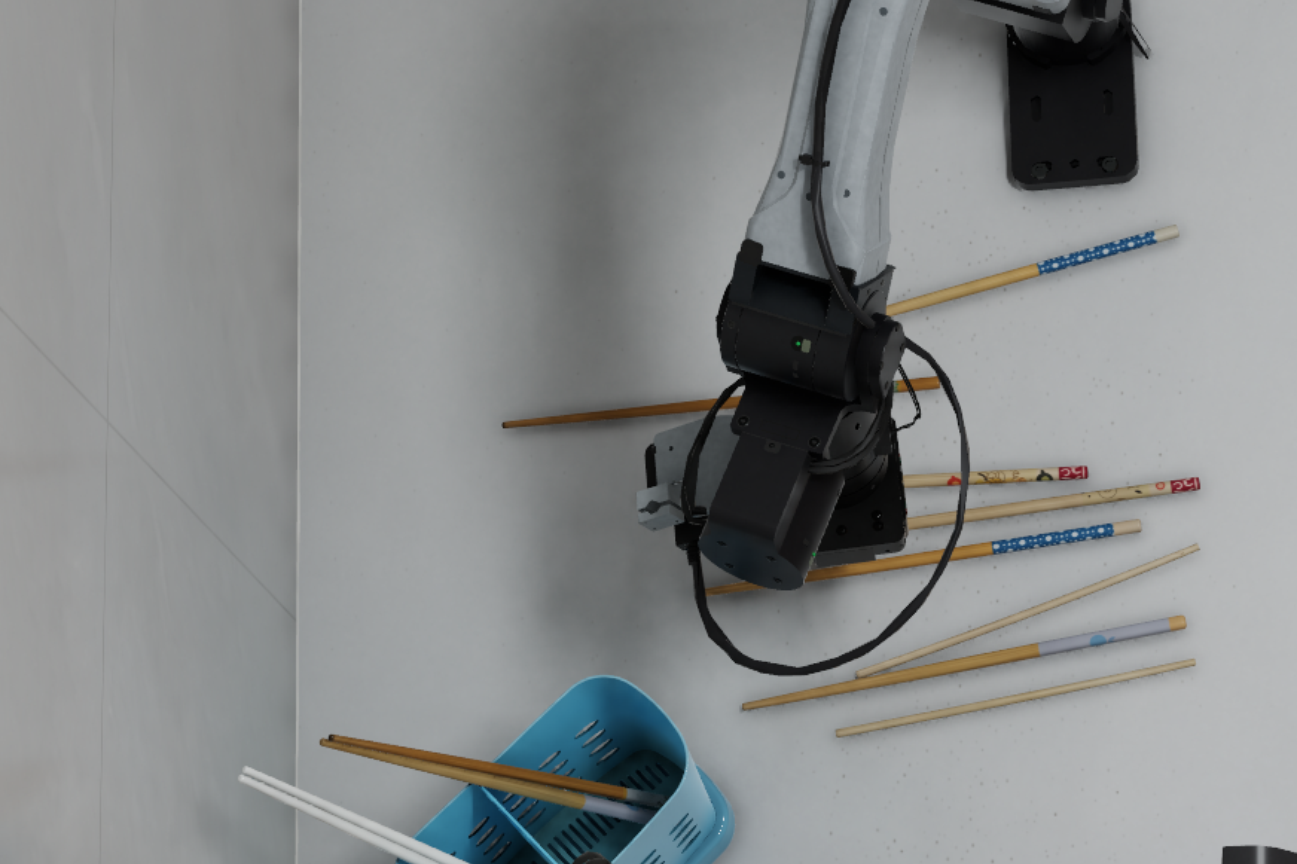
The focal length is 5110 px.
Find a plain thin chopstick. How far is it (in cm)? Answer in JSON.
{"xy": [1175, 663], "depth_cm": 273.6}
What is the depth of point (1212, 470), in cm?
277.3
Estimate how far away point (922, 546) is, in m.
2.78
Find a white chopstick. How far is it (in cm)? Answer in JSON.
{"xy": [377, 830], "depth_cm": 260.4}
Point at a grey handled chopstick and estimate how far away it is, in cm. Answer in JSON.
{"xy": [638, 814], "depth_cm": 269.4}
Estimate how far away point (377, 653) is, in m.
2.81
